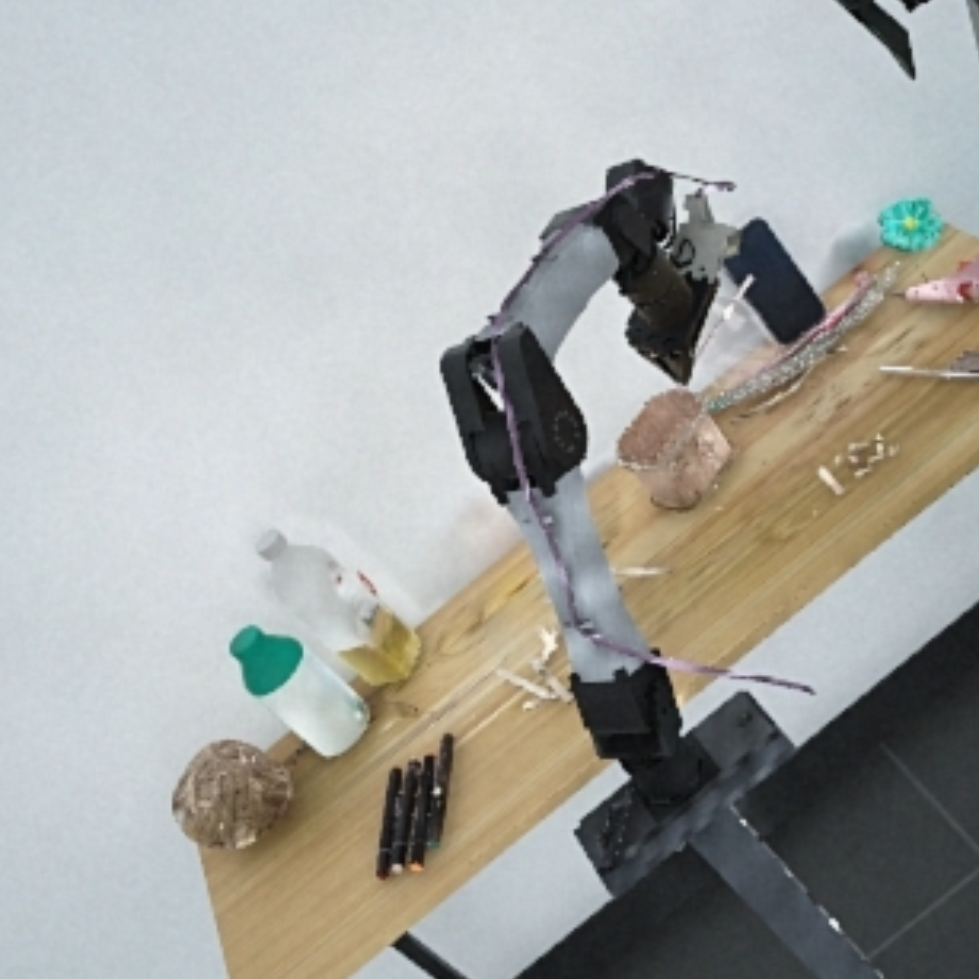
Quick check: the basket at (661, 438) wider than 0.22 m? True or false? False
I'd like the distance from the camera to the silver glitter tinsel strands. 1.71 m
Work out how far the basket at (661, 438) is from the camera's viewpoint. 1.70 m
